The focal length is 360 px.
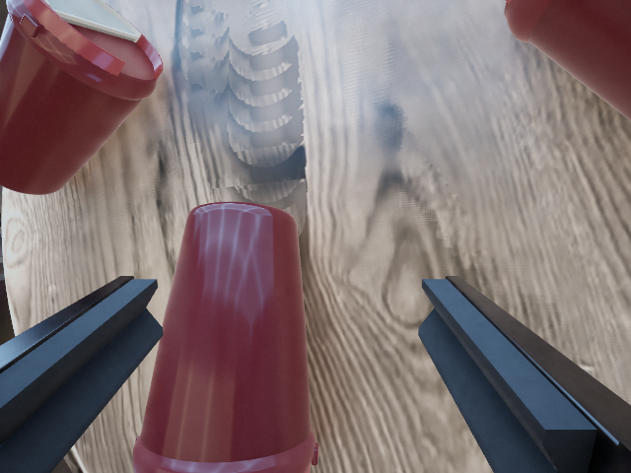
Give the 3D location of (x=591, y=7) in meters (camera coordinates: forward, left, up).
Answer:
(0.122, -0.095, 0.079)

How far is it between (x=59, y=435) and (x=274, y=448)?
103 mm

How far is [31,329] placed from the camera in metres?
0.078

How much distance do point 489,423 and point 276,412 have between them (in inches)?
4.23

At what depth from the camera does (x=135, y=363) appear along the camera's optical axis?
0.319 ft

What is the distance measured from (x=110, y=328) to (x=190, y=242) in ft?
0.305

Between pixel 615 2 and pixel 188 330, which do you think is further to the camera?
pixel 188 330

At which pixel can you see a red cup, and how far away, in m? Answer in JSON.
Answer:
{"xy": [248, 275], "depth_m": 0.166}

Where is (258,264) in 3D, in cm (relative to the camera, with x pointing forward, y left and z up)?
(16.9, 2.7, -1.3)

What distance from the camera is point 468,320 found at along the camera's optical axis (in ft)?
0.275

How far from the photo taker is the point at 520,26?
0.147m

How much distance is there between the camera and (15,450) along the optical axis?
0.203 feet

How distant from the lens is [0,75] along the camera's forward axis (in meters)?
0.217

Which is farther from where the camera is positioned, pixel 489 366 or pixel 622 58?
pixel 622 58

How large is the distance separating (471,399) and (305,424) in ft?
0.374

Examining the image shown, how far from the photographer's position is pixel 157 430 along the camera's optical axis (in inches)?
6.00

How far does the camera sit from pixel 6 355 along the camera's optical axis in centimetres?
6.8

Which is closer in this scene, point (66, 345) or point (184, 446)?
point (66, 345)
